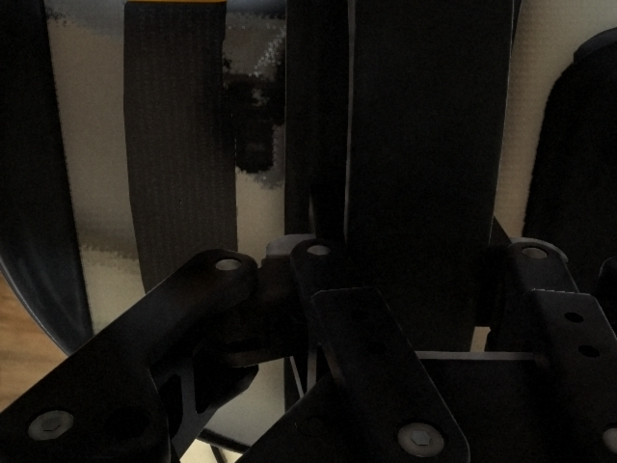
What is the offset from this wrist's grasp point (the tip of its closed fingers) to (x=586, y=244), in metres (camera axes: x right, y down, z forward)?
(0.059, 0.007, 0.009)

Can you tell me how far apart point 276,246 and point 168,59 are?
6.4cm

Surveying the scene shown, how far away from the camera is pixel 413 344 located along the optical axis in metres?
0.146

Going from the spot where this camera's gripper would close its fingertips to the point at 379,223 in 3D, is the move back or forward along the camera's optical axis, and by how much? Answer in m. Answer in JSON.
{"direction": "back", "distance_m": 0.042}

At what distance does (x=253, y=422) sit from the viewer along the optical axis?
0.750 ft

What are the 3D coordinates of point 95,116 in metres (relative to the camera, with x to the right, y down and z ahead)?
(-0.059, -0.032, 0.174)

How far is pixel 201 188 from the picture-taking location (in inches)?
7.13

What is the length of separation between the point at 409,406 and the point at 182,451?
5.0 cm

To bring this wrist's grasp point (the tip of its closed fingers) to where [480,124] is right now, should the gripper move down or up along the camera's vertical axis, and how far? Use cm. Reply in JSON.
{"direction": "up", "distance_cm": 1.8}

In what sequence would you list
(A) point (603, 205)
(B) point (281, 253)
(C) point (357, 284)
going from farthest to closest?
(A) point (603, 205), (B) point (281, 253), (C) point (357, 284)

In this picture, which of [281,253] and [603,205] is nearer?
[281,253]

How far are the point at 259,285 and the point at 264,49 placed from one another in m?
0.072

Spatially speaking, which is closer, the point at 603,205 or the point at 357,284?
the point at 357,284

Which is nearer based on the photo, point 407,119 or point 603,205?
point 407,119

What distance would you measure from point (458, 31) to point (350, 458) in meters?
0.083

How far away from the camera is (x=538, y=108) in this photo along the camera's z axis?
176 millimetres

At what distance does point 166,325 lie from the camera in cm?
10.1

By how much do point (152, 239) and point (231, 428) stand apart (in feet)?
0.277

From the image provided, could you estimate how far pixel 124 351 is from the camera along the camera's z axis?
0.311 ft

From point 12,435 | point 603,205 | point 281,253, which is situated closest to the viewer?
point 12,435

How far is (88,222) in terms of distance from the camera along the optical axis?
0.188m

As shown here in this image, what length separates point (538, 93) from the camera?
0.174m

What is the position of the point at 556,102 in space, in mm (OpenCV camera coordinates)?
(69, -36, 174)

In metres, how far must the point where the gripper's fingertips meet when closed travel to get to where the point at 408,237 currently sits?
0.041

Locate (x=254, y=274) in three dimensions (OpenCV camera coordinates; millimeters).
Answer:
(-10, 8, 120)

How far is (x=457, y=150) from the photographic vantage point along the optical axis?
0.127 m

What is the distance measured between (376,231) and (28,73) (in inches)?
4.19
